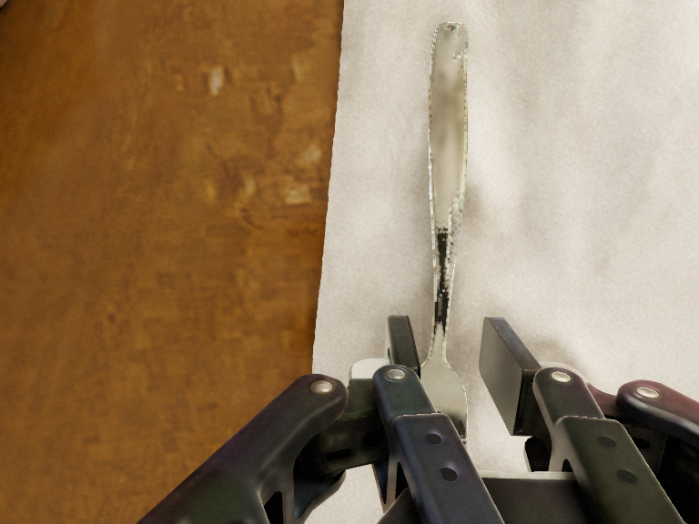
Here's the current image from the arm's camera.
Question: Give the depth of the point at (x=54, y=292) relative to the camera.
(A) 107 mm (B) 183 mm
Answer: B

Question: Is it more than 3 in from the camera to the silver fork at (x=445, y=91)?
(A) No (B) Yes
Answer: B

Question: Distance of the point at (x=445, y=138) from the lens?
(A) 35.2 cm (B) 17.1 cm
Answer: B

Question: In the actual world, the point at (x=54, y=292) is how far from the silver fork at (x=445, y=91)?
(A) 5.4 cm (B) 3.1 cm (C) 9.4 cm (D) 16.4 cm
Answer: D

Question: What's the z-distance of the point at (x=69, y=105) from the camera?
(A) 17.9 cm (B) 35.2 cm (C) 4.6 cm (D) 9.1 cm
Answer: A

